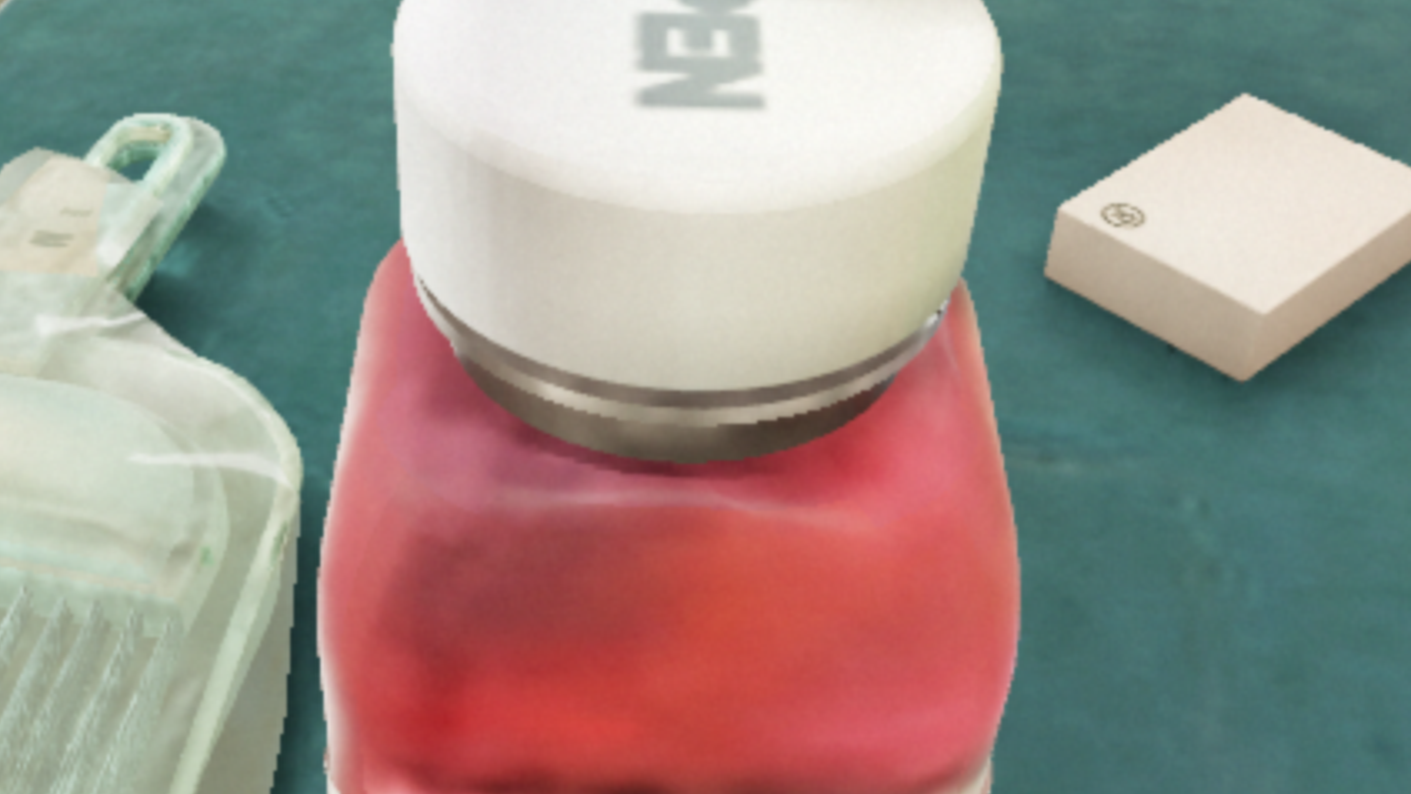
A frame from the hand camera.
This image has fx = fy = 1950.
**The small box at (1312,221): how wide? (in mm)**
60

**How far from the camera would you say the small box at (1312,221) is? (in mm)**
423

